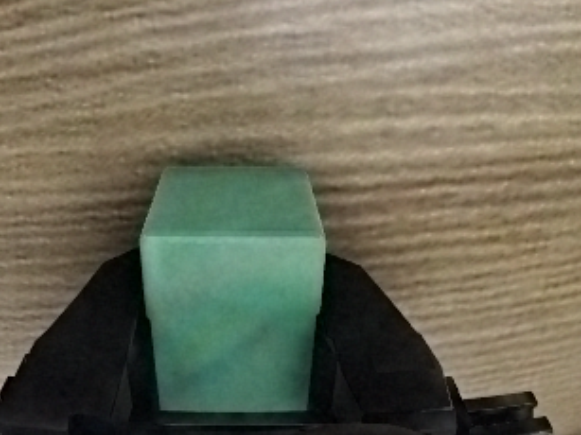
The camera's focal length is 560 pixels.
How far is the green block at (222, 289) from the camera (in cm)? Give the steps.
Actual size: about 2.8 cm
Edges: (144, 289), (321, 289)
Size in the image = 321 - 144 = 177 px
Distance from the camera = focal length * actual size / size in the image = 560 * 2.8 / 177 = 8.9 cm
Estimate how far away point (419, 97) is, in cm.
10.8
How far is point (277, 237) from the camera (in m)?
0.085
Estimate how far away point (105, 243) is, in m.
0.121
